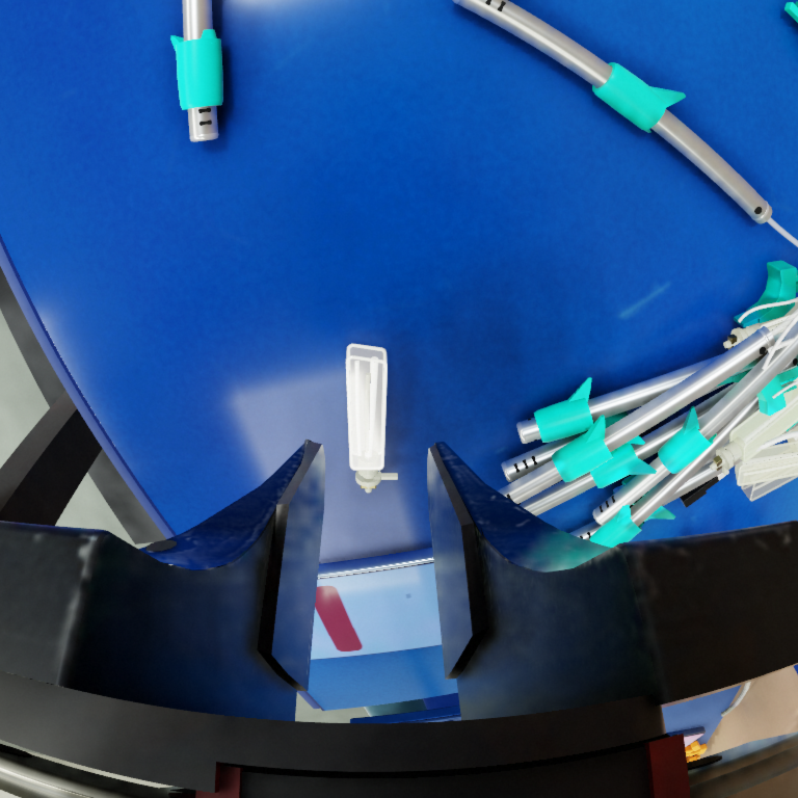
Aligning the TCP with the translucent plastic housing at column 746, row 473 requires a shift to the right.
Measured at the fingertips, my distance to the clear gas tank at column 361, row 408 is 4.0 cm.
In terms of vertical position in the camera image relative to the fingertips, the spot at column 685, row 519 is further down.
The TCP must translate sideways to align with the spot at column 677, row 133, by 9.7 cm right.
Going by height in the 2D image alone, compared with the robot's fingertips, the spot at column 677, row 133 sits higher.
